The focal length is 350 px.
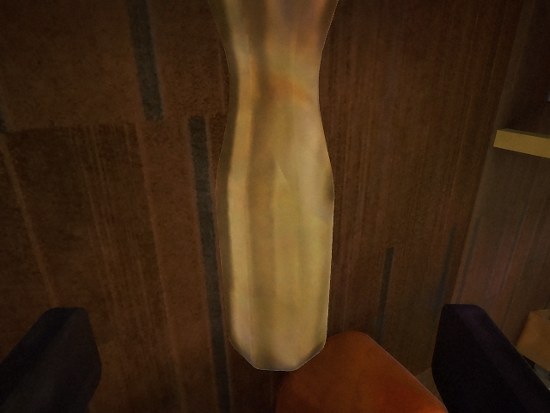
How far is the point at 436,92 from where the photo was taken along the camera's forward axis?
1.289 metres

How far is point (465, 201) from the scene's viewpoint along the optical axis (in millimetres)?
1634

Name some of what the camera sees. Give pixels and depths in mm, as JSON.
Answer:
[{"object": "foosball rod handle", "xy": [272, 280], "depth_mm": 98}]

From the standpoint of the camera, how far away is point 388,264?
150.7 centimetres

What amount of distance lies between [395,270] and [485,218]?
617mm

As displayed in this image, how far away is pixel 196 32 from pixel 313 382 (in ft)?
4.008

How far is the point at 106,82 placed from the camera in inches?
30.37

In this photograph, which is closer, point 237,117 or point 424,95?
point 237,117

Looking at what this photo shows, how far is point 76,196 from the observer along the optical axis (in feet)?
2.693

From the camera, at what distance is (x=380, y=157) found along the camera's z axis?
1.262 metres

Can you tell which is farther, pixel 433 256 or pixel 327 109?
pixel 433 256

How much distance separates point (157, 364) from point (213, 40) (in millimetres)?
952

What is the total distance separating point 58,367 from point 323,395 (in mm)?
1383

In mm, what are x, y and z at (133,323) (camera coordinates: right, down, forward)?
(-406, 337, 1008)

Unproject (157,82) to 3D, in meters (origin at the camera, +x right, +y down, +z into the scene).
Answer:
(-0.274, -0.290, 0.821)

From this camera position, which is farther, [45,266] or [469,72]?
[469,72]

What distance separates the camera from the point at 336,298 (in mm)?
1417

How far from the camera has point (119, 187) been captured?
860 millimetres
